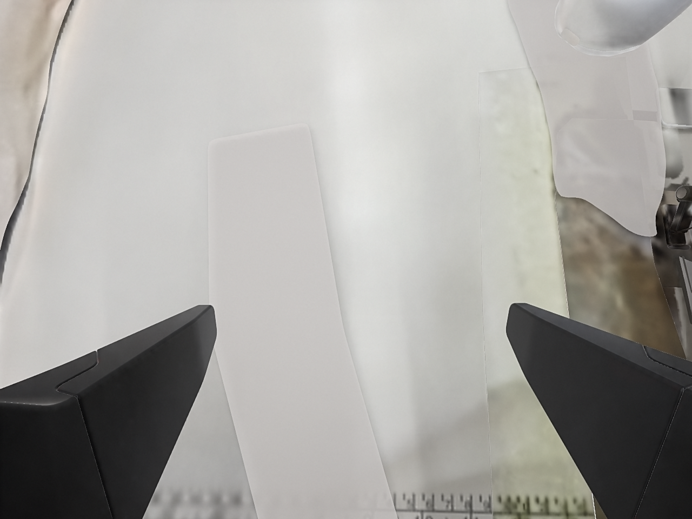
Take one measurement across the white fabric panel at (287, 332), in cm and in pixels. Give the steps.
Actual size ≈ 7.2 cm
Edge pixels: (214, 349), (342, 320)
Apparent size = √((342 - 214)² + (349 - 320)²) = 131 px
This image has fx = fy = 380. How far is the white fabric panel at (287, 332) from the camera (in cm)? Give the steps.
Distance from the camera = focal length × actual size / apparent size = 380 × 7.2 / 131 = 20.9 cm
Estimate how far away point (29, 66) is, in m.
0.234
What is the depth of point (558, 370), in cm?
9.0
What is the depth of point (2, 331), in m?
0.208
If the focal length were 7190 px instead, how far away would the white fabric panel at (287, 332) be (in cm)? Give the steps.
Distance from the camera = focal length × actual size / apparent size = 7190 × 7.2 / 131 = 395.2 cm
